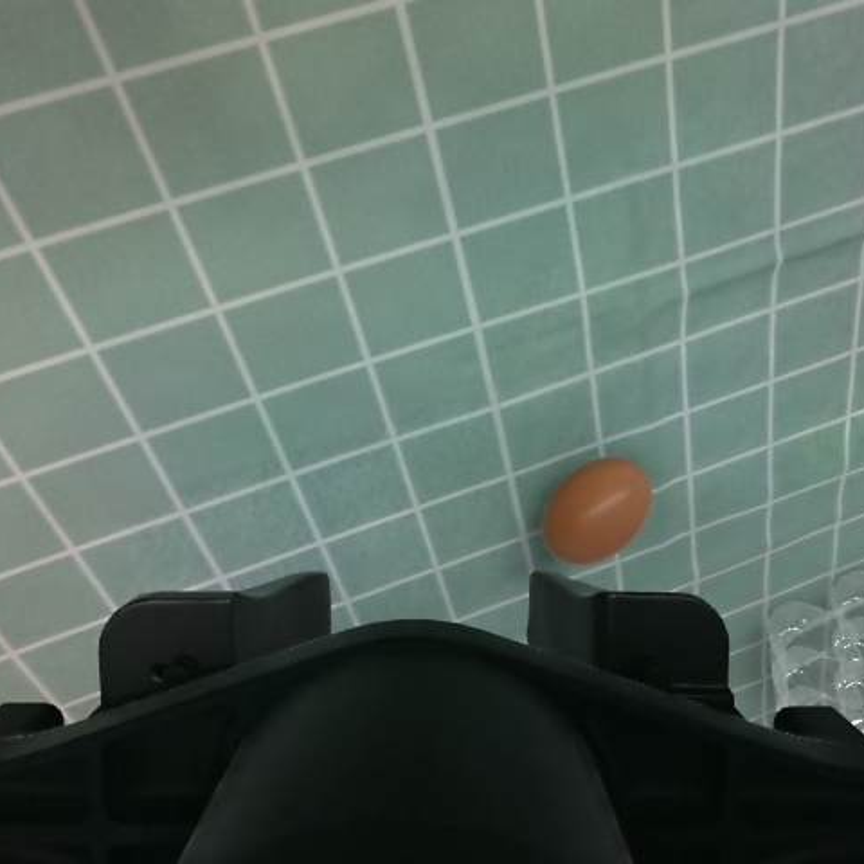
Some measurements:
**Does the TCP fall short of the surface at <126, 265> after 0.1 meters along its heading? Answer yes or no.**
no

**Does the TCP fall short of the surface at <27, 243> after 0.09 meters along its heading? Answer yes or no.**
no

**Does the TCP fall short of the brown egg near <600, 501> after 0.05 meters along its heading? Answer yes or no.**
yes

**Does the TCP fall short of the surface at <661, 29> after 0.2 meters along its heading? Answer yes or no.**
no

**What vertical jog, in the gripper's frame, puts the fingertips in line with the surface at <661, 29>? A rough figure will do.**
Go 19 centimeters up.

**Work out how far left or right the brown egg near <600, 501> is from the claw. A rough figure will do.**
About 7 centimeters to the right.

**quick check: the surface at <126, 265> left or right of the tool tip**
Should be left.

